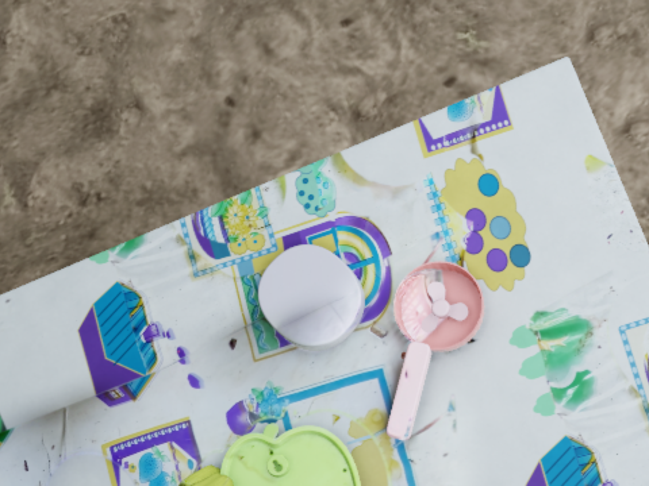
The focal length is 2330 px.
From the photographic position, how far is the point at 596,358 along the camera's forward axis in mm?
2690

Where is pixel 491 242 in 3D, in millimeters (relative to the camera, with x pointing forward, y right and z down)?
(2753, 197, -1)

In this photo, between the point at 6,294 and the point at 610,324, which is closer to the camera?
the point at 610,324

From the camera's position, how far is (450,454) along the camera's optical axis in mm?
2704

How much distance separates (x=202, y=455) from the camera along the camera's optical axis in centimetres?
276.2

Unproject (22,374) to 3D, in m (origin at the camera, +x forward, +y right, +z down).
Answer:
(2.849, -0.369, 0.161)

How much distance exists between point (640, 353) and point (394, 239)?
1.068ft

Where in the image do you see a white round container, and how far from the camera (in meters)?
(302, 286), 2.768 meters

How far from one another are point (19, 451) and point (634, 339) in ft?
2.479

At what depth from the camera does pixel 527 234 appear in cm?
274.6

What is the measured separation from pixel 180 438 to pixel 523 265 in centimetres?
45.7

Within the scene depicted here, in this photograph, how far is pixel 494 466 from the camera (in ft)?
8.817

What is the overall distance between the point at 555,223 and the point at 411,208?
17.4cm

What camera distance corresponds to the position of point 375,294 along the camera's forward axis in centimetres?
276.9

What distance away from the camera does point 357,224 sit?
2796mm

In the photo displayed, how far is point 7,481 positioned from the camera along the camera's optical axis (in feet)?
9.265

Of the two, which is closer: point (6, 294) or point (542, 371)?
point (542, 371)
